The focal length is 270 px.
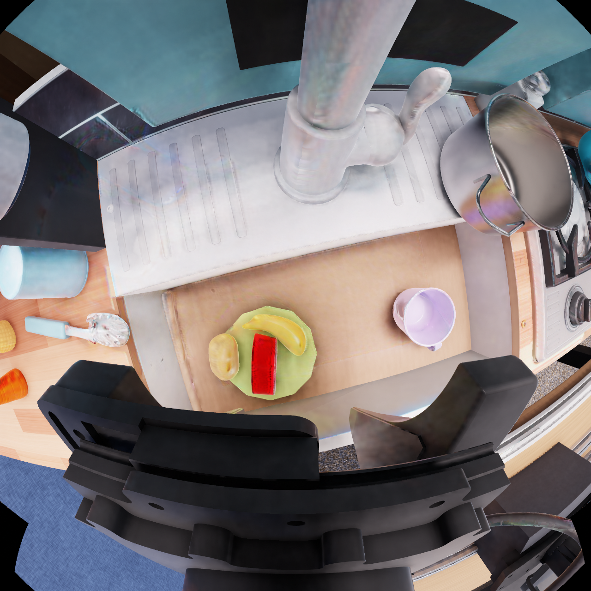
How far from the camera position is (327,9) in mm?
38

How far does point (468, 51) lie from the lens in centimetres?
7.4

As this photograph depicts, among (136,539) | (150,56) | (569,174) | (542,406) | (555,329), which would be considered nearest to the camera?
(136,539)

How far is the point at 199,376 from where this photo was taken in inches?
10.46

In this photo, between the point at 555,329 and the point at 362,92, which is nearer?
the point at 362,92

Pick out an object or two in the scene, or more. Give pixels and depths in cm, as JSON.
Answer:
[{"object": "purple cup", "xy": [431, 307], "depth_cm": 25.5}, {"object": "silver metal pot", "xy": [491, 159], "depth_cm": 10.9}, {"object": "tap spout", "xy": [339, 86], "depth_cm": 6.6}, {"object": "tap lever", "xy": [380, 130], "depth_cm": 11.3}, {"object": "yellow tan round food", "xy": [224, 352], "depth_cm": 23.8}, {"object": "knob", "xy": [579, 314], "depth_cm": 16.1}]

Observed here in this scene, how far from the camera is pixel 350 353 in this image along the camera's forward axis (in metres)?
0.271

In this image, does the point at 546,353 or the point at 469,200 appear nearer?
the point at 469,200

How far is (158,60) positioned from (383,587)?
0.161m

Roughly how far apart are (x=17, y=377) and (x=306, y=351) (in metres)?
0.307

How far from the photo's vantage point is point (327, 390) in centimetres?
27.3

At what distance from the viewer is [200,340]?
0.267 meters

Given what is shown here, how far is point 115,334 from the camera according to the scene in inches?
6.68

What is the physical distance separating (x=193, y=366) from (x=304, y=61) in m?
0.274

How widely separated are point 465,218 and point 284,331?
17.8 cm

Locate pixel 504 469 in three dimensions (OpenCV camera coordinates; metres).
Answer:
(0.249, 0.207, 0.207)

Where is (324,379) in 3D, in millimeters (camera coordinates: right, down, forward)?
(30, 88, 272)

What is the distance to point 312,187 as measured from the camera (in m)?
0.150
